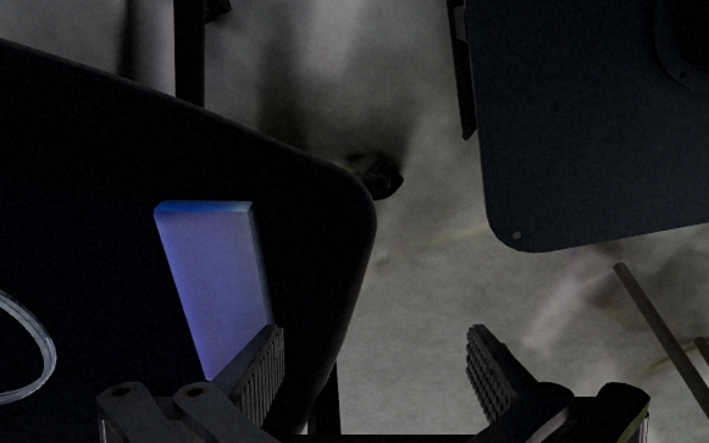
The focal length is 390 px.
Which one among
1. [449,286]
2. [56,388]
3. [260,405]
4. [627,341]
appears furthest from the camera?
[627,341]

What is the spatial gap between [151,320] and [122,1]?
55.5cm

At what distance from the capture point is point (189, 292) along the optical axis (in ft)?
0.866

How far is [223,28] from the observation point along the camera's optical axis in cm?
63.3

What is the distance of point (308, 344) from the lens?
30.8 cm

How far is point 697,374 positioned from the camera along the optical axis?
613mm

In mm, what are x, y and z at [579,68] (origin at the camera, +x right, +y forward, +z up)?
(233, 397, 157)

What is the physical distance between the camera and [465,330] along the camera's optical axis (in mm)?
926

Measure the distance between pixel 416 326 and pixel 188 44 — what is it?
2.363 ft

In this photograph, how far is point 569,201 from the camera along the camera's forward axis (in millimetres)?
472

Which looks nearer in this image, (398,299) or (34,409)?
(34,409)

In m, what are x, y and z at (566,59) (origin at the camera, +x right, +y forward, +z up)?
(0.218, 0.394, 0.166)

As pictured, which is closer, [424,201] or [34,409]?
[34,409]

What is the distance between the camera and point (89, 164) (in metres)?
0.241

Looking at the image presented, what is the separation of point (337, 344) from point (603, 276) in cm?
75.2

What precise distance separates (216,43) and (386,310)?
0.626 m

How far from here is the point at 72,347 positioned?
0.319 meters

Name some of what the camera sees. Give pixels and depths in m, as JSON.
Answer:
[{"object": "blue flat box", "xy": [219, 291], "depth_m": 0.262}]
